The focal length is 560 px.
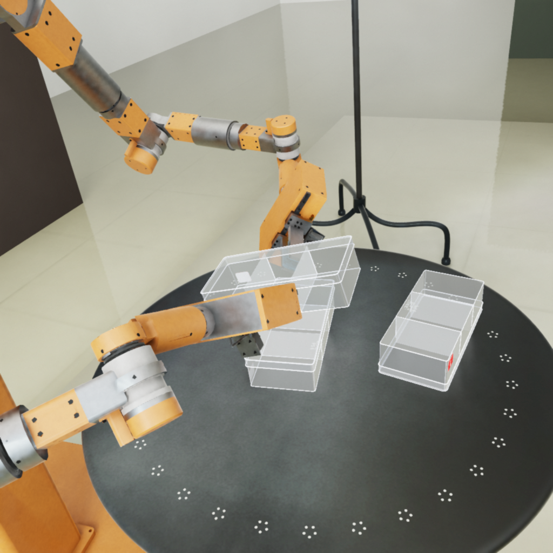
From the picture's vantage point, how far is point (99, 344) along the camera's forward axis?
0.479 meters

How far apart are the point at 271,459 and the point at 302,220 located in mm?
366

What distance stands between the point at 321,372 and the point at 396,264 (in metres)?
0.319

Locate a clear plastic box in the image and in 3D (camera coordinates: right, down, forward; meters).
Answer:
(441,337), at (0.231, 0.085, 0.785)

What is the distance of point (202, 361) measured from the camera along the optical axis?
2.872 ft

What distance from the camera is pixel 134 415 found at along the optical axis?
0.466m

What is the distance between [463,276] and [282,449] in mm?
483

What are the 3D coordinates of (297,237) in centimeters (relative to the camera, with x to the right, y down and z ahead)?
(3.2, -6.0, 87.2)

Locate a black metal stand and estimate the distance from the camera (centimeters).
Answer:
[445,260], 230.7 centimeters

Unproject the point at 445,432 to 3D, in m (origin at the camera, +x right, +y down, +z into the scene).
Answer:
(0.214, 0.198, 0.713)

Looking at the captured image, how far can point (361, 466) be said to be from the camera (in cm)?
68.3

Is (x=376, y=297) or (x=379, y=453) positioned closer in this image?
(x=379, y=453)

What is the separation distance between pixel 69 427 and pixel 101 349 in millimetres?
68

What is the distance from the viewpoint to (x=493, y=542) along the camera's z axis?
58.7 centimetres

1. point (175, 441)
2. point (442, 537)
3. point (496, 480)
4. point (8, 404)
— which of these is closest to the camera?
point (442, 537)

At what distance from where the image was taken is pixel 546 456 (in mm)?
668

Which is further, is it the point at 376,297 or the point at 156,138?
the point at 156,138

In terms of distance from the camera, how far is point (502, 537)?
59.1cm

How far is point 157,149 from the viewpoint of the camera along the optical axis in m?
1.155
